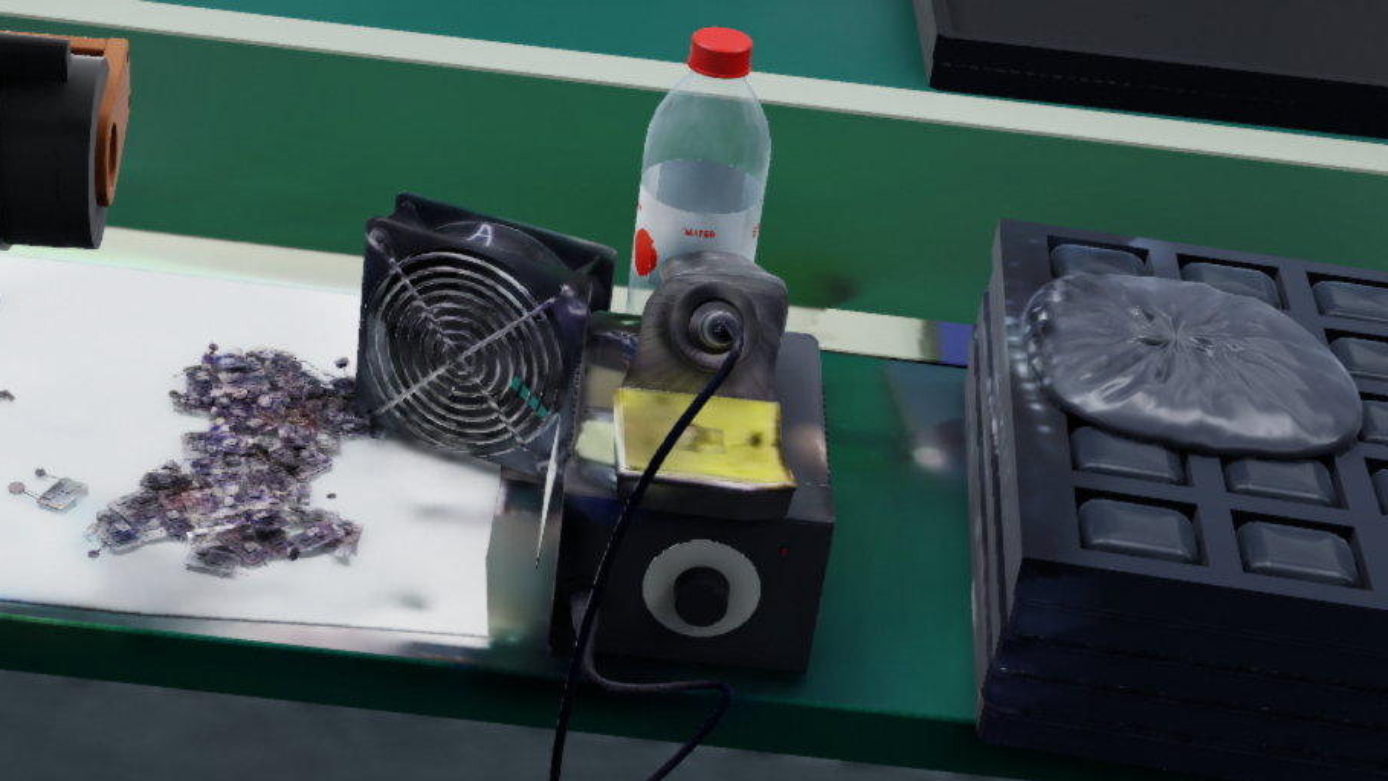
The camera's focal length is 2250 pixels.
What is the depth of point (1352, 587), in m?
0.977
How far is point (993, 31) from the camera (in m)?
1.691
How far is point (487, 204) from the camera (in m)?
1.433
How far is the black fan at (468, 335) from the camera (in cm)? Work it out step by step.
True span: about 12.7 cm
Edges: (437, 446), (502, 217)
Span in pixels = sqrt((502 - 437)^2 + (446 - 217)^2) = 238 px
Depth = focal length * true span / span in pixels = 2250 * 12.7 / 238 = 120.1 cm
